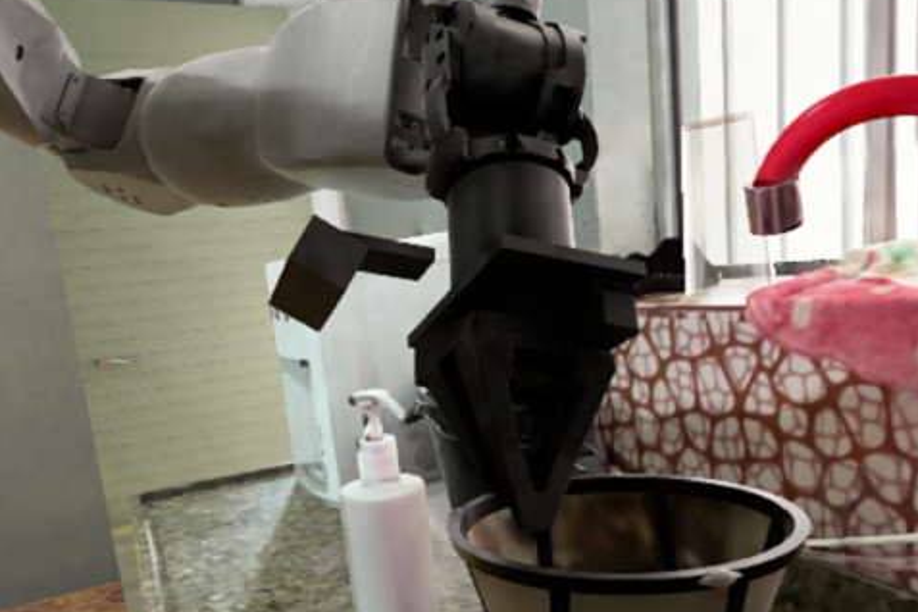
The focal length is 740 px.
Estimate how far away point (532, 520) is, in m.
0.295
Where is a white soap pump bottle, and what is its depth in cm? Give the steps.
Pixel: (380, 574)
Edges: (344, 540), (428, 529)
Size in pixels = √((428 − 344)² + (540 − 529)²) = 85 px
True size ≈ 7.1 cm
Distance = focal length × true size / size in pixels = 740 × 7.1 / 85 = 61.8 cm
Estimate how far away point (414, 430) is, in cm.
110.1
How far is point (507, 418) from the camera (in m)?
0.294
